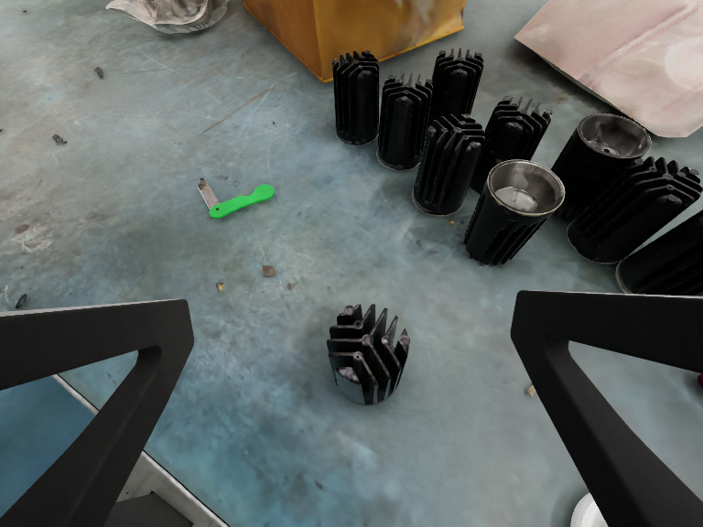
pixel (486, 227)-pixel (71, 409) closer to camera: pixel (486, 227)
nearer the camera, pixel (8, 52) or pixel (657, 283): pixel (657, 283)
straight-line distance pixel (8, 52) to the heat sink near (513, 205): 73.7 centimetres
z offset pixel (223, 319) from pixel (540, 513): 6.8 centimetres
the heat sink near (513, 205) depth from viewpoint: 23.1 centimetres
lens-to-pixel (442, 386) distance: 22.4 centimetres
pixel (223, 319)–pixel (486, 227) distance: 21.5 centimetres
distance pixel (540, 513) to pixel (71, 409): 135.6 centimetres
